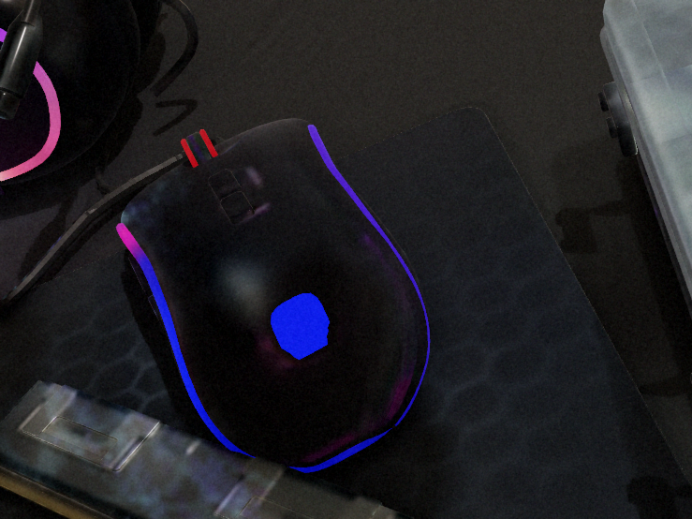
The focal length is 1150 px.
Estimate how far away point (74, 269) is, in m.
0.352
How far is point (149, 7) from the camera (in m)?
0.393
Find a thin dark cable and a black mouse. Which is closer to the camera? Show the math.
Thin dark cable: pixel (21, 290), depth ~ 34.1 cm
Black mouse: pixel (301, 384), depth ~ 25.3 cm
Compare the depths: 25.3 < 34.1
Closer to the camera: black mouse
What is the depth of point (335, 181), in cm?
28.5
